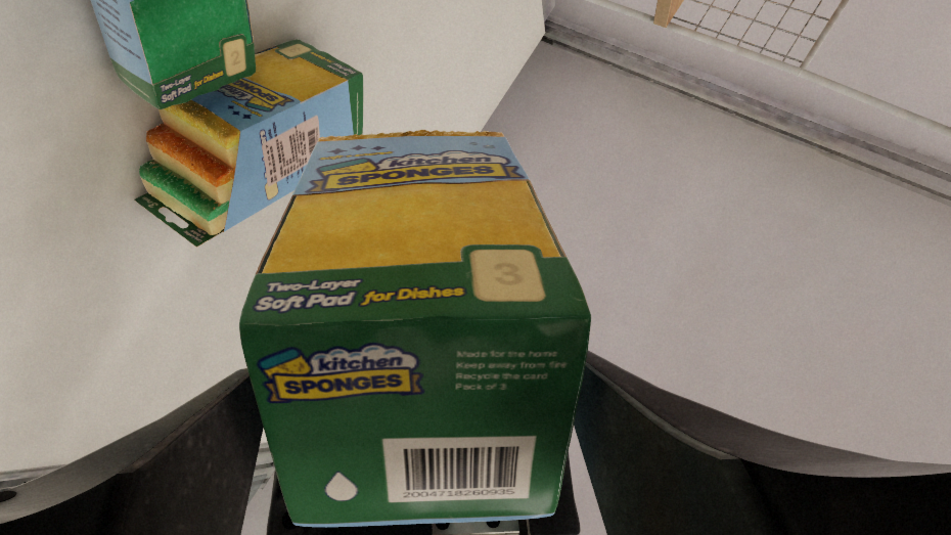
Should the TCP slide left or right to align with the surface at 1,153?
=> left
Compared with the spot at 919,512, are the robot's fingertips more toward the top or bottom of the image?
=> top
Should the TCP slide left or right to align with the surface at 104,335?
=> left
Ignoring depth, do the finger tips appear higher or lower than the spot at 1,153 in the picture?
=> lower
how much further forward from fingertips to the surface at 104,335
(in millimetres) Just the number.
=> 176
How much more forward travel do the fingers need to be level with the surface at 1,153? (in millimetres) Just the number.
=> 179
